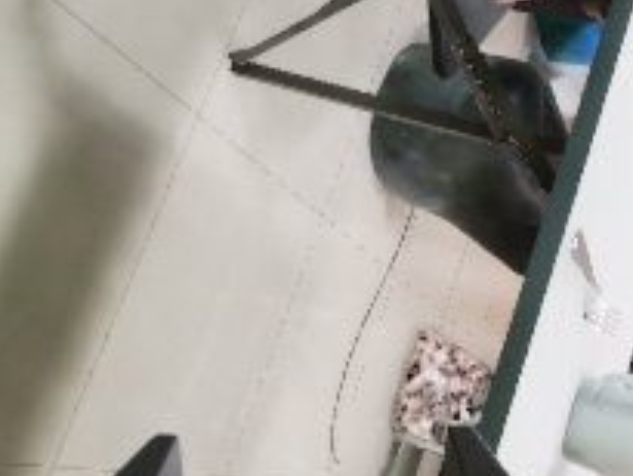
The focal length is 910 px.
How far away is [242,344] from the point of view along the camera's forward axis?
188.1 centimetres

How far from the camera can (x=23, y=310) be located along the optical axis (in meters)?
1.28

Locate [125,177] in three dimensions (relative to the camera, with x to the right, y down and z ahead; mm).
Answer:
(-291, -96, 1391)

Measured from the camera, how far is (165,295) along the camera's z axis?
158.0 cm

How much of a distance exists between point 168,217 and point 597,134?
39.63 inches

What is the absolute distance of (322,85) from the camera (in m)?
1.48

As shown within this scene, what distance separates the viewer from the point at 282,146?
180.0 cm

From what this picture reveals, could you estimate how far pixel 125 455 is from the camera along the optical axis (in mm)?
1612

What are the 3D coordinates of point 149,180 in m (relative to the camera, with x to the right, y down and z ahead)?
(-0.264, -0.095, 1.448)

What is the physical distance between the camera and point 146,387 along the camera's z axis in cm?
161.1

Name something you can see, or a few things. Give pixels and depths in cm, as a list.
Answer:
- grey mug [616,443]: 81.1 cm

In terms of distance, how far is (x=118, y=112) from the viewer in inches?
52.53

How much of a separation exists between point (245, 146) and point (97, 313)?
43.0 cm
